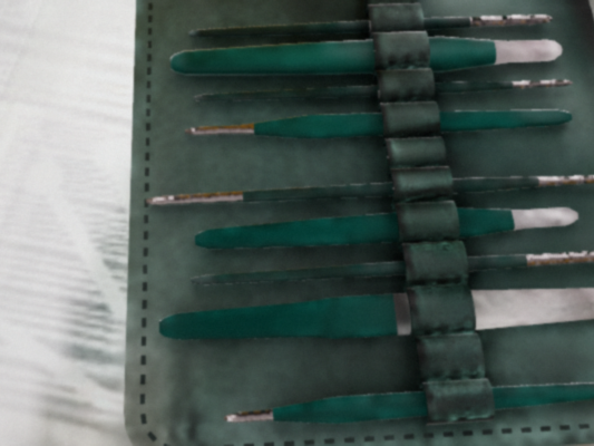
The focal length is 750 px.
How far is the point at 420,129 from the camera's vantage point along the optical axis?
16.3cm

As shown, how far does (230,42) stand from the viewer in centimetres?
17.5

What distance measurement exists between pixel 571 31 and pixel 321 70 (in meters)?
0.06

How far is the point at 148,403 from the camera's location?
0.14 metres

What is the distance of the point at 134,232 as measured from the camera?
6.10 inches

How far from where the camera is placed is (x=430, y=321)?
14.4cm

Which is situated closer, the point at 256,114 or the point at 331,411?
the point at 331,411

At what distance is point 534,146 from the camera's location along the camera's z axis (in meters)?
0.17

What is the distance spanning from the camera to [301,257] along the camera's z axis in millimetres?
154

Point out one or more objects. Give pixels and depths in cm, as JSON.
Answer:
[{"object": "thin dark pick", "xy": [240, 32], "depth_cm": 17.4}]

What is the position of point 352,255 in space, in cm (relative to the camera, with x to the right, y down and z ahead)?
(1.1, 0.7, 15.4)

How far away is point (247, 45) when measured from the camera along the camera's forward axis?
0.17 m

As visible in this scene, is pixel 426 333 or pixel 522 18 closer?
pixel 426 333

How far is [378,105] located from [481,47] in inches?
1.12

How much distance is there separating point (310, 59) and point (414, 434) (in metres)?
0.08

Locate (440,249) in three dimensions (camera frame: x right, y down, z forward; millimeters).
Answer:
(29, 5, 150)

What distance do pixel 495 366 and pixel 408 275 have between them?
0.079ft
